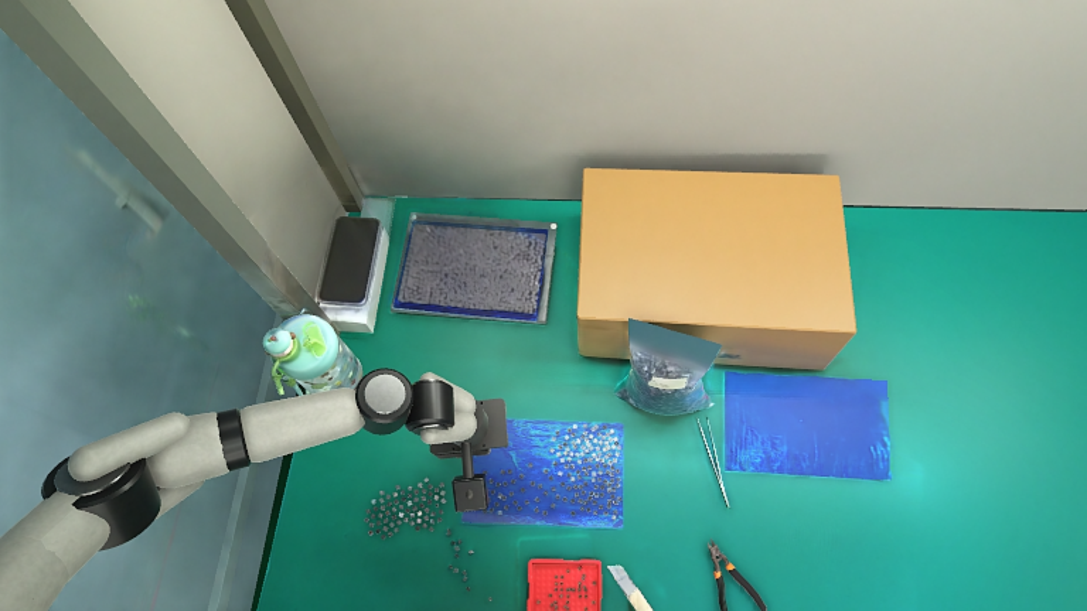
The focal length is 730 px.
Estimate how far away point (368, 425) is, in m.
0.815
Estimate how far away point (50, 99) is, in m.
1.046
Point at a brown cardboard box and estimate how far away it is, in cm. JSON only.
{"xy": [701, 252], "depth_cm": 102.3}
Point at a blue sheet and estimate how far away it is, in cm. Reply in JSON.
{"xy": [527, 436], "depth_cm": 108.1}
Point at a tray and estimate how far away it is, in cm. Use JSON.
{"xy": [513, 224], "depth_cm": 123.0}
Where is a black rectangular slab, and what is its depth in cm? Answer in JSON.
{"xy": [353, 236], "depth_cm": 118.1}
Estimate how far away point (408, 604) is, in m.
0.995
